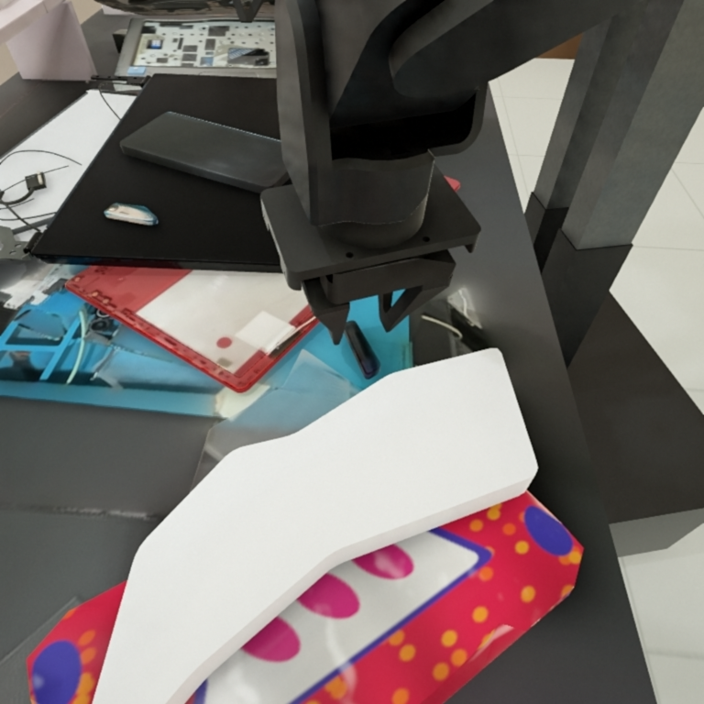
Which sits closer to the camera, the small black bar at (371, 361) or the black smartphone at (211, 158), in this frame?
the small black bar
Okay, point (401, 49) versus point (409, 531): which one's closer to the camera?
point (401, 49)
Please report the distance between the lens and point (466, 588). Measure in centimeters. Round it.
17 cm
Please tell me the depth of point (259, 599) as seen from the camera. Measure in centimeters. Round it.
15 cm
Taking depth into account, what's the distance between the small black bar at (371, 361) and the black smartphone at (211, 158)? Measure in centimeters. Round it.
27 cm
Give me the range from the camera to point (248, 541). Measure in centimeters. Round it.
16 cm
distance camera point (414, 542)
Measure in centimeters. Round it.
18 cm
